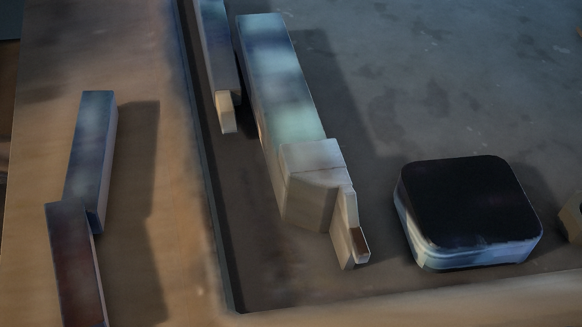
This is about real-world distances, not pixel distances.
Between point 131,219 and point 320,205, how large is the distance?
3.09 inches

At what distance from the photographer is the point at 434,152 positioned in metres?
0.285

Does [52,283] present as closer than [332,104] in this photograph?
Yes

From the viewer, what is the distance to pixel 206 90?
30.0cm

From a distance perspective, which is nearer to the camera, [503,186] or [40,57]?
[503,186]

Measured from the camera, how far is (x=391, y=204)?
26.3 centimetres

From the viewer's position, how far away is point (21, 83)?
0.963 feet

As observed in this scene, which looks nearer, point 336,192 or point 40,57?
point 336,192

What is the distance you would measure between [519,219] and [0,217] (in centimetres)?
28.5

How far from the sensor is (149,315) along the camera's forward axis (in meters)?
0.220

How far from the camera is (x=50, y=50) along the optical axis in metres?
0.311

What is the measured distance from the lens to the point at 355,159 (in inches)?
10.95

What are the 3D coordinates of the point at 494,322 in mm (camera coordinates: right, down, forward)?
(77, 61, 229)

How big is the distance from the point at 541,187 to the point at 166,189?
0.169 m

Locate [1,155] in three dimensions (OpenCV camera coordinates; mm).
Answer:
(-151, -4, 314)

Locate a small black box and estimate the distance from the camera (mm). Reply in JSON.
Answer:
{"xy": [489, 219], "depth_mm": 237}

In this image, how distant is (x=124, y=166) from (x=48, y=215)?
0.048 meters

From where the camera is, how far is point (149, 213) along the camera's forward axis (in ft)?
0.820
